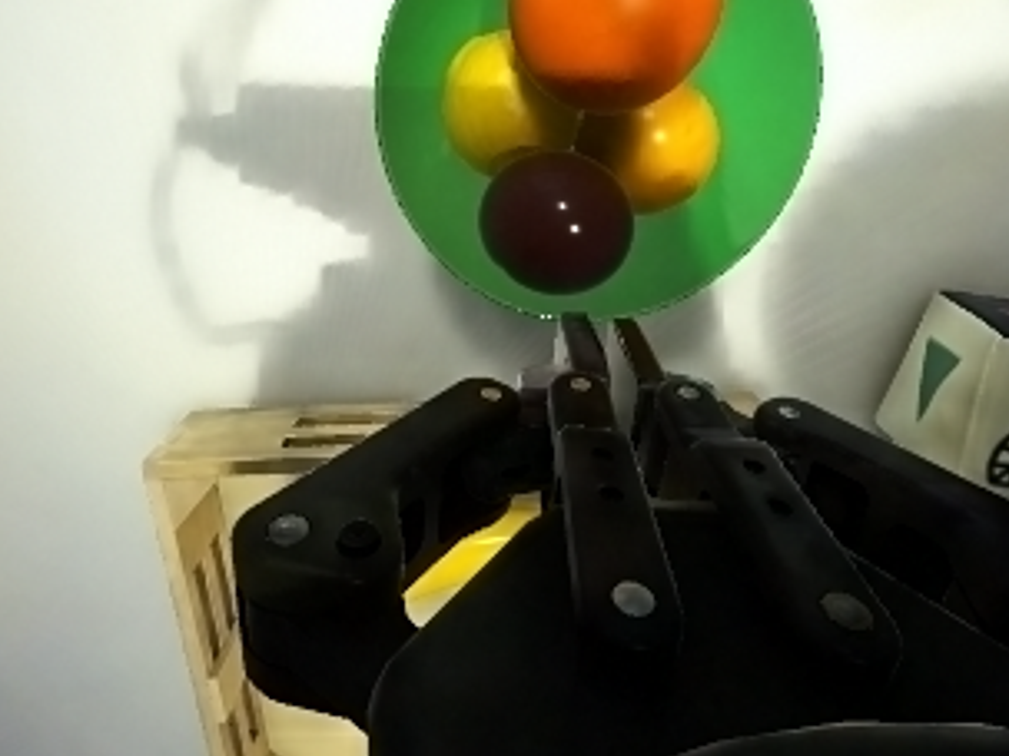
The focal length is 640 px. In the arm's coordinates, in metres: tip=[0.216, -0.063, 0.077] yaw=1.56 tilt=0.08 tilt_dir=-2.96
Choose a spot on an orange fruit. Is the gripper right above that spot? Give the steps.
Orange fruit: at (642, 24)
Where the gripper would land: (568, 282)
Gap right in the image ≈ 0.010 m
Gap up in the image ≈ 0.086 m
Image right, in the arm's axes = (cos(yaw), sin(yaw)) = (cos(1.56), sin(1.56)) = (0.011, 1.000)
Image up, in the arm's axes = (-sin(yaw), cos(yaw)) = (-1.000, 0.011)
Move = gap right * image right + gap up * image up = 0.010 * (0.011, 1.000) + 0.086 * (-1.000, 0.011) = (-0.086, 0.011) m
Target = tip + move = (0.216, -0.063) + (-0.086, 0.011) = (0.130, -0.052) m
Distance to move = sqrt((-0.086)^2 + 0.011^2) = 0.087 m
Lined up (within 0.02 m)? 0.087 >= 0.02, so no
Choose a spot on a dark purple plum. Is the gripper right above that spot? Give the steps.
Dark purple plum: at (559, 227)
Where the gripper would land: (568, 282)
Gap right in the image ≈ -0.006 m
Gap up in the image ≈ 0.021 m
Image right, in the arm's axes = (cos(yaw), sin(yaw)) = (cos(1.56), sin(1.56)) = (0.011, 1.000)
Image up, in the arm's axes = (-sin(yaw), cos(yaw)) = (-1.000, 0.011)
Move = gap right * image right + gap up * image up = -0.006 * (0.011, 1.000) + 0.021 * (-1.000, 0.011) = (-0.021, -0.006) m
Target = tip + move = (0.216, -0.063) + (-0.021, -0.006) = (0.195, -0.069) m
Distance to move = sqrt((-0.021)^2 + (-0.006)^2) = 0.022 m
Lined up (within 0.02 m)? 0.022 >= 0.02, so no
